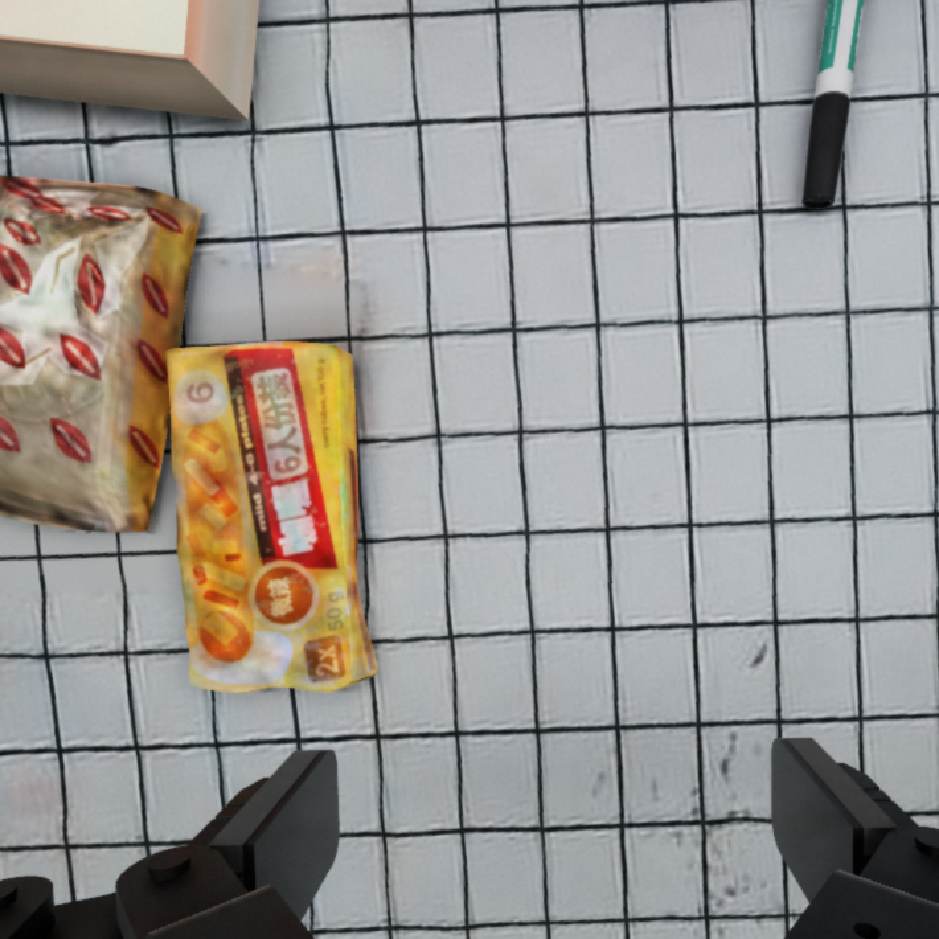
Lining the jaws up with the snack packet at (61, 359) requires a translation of 210 millimetres left and 110 millimetres up.
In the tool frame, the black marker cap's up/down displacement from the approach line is 202 millimetres up.
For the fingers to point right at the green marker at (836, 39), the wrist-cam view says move up.
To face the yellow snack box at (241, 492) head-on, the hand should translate 137 millimetres left and 53 millimetres up.
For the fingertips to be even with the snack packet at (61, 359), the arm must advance 164 millimetres.
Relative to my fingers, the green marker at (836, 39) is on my right.
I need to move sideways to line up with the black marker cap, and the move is 119 millimetres right.
